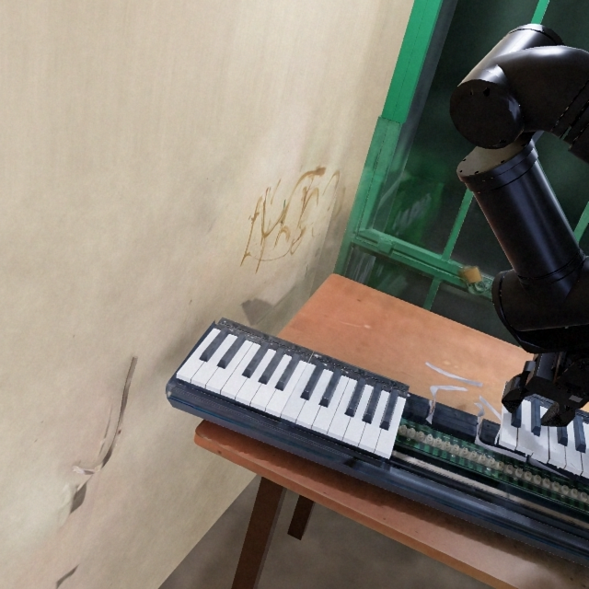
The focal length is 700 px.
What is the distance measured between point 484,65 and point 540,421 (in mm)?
601

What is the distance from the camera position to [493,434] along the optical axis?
110.5 cm

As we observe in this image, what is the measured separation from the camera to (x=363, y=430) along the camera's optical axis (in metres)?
1.014

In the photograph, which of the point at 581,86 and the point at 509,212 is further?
the point at 509,212

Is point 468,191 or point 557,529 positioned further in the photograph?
point 468,191

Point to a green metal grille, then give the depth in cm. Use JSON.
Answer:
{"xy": [390, 118], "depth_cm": 144.2}

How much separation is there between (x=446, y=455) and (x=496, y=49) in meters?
0.597

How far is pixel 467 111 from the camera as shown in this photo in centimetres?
67.0

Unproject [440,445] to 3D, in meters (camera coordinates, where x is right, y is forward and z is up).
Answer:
(0.220, 1.054, -0.228)

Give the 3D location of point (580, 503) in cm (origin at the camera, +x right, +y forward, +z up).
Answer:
(41.5, 101.5, -30.4)

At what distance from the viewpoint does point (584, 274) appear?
76.3 centimetres

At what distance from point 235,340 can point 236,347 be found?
0.050 ft

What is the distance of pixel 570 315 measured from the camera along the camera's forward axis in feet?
2.566

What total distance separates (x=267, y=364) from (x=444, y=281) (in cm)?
60.1

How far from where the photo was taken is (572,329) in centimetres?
84.0

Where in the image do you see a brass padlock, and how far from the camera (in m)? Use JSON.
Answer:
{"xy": [473, 271], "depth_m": 1.493}

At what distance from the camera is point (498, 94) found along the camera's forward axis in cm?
64.0

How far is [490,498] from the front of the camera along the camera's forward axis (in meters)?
1.018

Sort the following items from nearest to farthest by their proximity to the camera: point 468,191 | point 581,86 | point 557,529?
point 581,86 → point 557,529 → point 468,191
